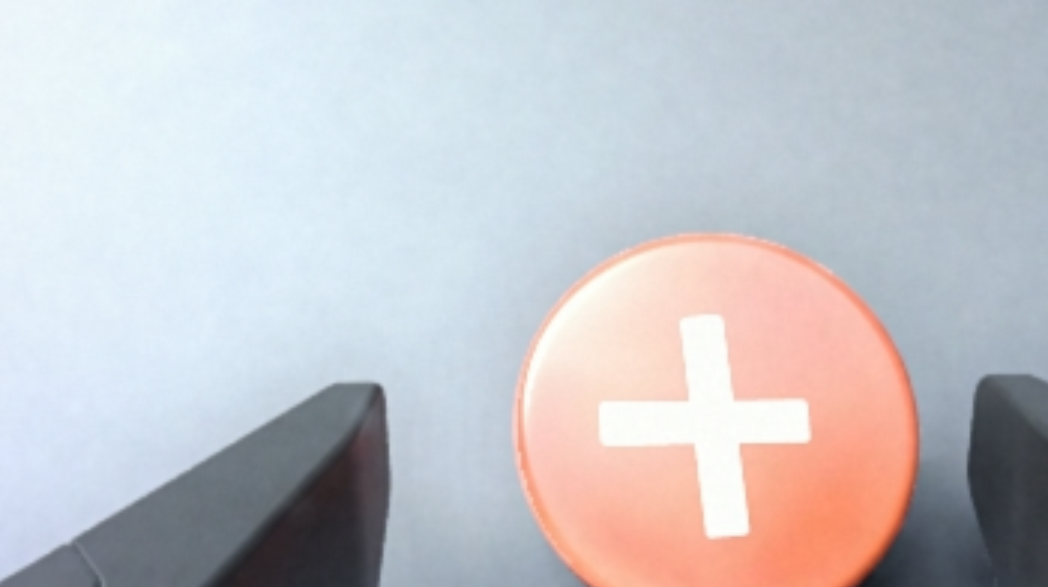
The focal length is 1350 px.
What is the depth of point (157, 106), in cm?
13.7
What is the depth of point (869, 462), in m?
0.09
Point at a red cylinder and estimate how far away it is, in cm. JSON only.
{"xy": [756, 513], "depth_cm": 9.3}
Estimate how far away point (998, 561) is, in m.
0.10
